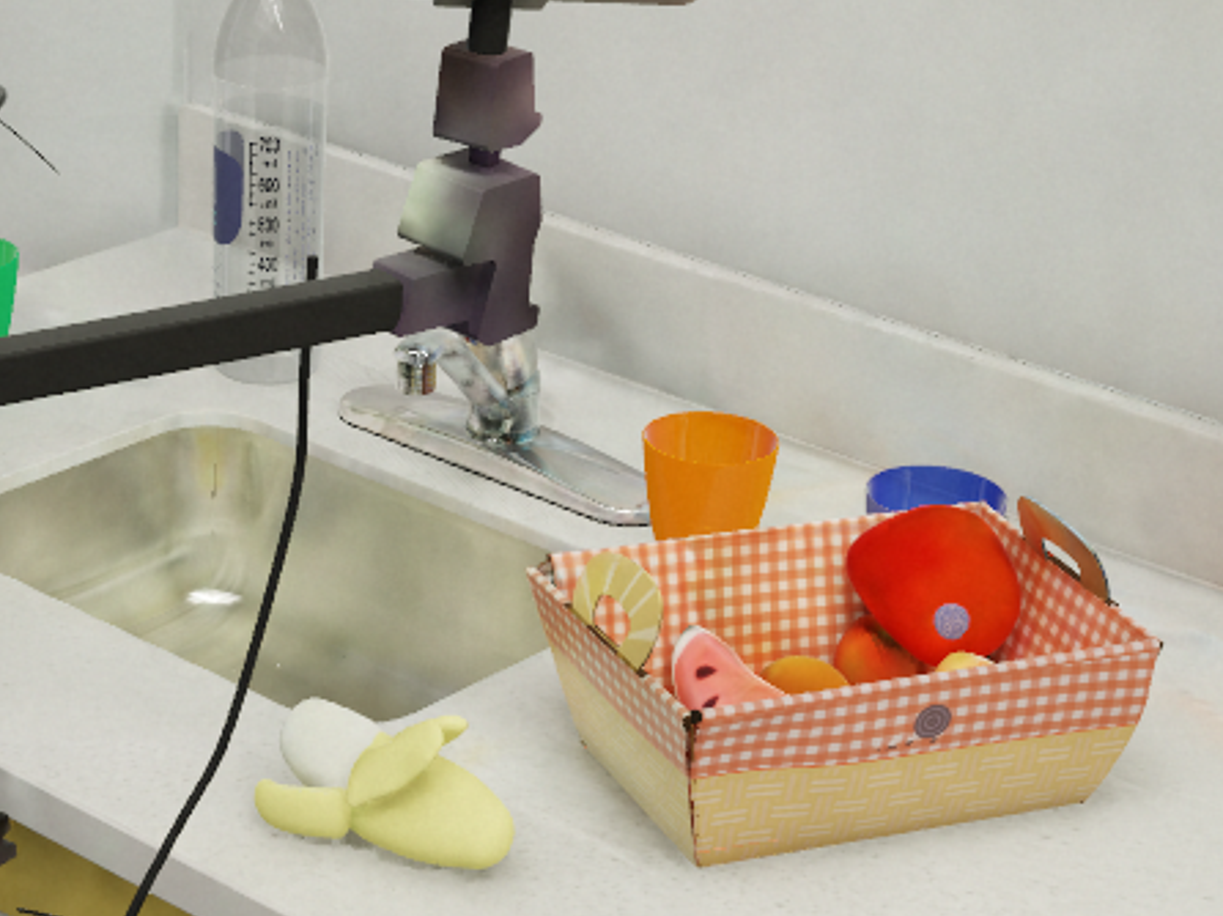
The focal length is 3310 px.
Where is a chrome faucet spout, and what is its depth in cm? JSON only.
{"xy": [475, 379], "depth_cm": 191.9}
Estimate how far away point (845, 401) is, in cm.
203.4
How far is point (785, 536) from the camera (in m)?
1.72
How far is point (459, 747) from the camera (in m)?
1.71
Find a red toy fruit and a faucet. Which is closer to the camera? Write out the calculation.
Red toy fruit: at (950, 560), depth ≈ 167.8 cm
Faucet: at (593, 486), depth ≈ 197.2 cm
Depths: 167.8 < 197.2
Closer: red toy fruit
